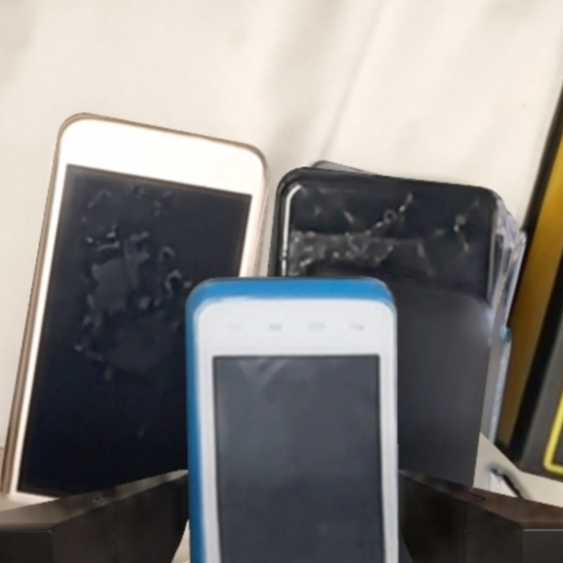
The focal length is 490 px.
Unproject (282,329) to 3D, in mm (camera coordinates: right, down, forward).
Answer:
(0, 14, 141)

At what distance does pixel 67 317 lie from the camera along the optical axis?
0.560 feet

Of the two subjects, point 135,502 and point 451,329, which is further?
point 451,329

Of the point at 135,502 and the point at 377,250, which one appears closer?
the point at 135,502

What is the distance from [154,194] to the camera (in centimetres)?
16.7

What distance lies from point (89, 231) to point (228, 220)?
0.047 m

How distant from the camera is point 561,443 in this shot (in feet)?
0.432

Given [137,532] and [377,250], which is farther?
[377,250]

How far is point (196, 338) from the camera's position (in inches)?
5.59

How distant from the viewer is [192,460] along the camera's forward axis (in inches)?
5.68

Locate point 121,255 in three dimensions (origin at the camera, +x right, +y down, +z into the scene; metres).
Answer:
(-0.055, -0.009, 0.169)

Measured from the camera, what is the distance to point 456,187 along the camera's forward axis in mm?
155

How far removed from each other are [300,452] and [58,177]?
0.120m

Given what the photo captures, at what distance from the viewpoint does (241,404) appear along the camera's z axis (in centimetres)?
14.3

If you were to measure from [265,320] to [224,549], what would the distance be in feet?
0.225

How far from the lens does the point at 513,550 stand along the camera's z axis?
0.269ft

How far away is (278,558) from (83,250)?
116 mm

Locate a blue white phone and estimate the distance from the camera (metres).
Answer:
[256,467], 0.144 metres
